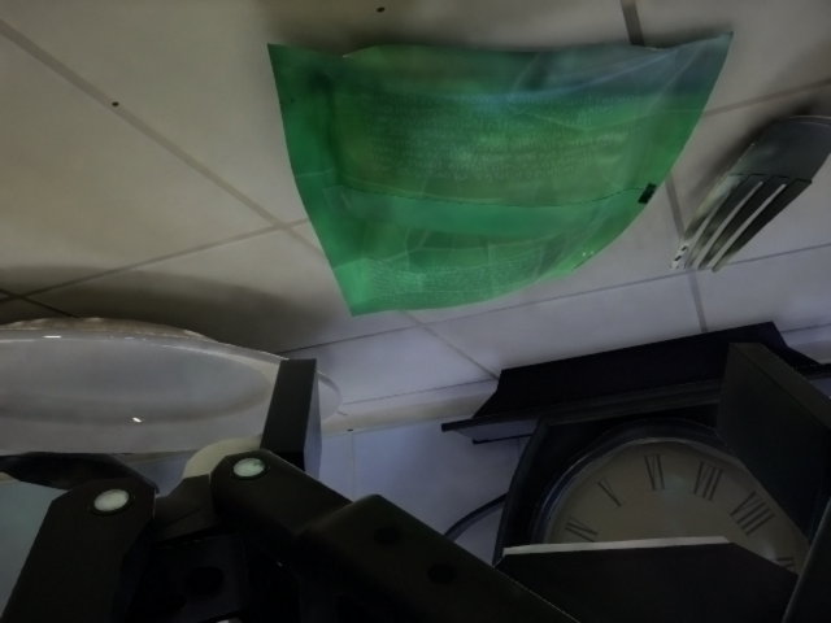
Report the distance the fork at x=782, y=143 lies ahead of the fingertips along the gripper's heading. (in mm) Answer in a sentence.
Looking down the gripper's axis, the fingertips are behind the fork at x=782, y=143 by 39 mm.
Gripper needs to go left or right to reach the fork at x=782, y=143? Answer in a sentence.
The side of the gripper that the fork at x=782, y=143 is on is the right.
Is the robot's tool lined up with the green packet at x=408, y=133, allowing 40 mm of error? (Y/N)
N
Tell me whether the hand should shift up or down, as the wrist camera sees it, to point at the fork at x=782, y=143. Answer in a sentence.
Aiming the end effector at the fork at x=782, y=143 requires, in the camera image, a move up.
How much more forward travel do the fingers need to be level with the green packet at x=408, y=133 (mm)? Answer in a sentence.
The green packet at x=408, y=133 lies ahead of the gripper tips, along the gripper axis, by 7 mm.
